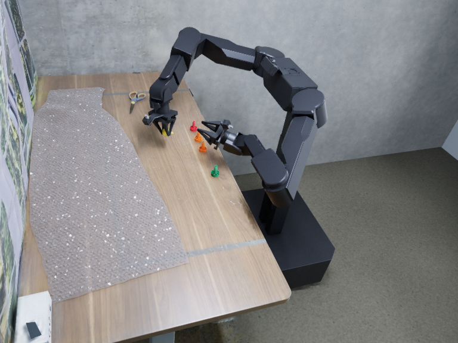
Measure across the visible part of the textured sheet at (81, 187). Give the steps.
True span: about 41.2 cm
Edge pixels: (29, 204), (144, 168)
Apparent span = sqrt((144 - 29)^2 + (204 - 168)^2) = 121 px
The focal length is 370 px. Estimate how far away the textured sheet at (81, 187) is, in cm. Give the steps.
Depth = focal length * true span / apparent span = 370 * 41.2 / 121 = 126.0 cm
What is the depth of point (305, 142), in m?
1.230
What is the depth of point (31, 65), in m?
1.682
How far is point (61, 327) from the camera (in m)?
0.940
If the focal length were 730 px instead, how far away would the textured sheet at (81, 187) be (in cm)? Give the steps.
Depth = focal length * true span / apparent span = 730 * 41.2 / 121 = 248.6 cm
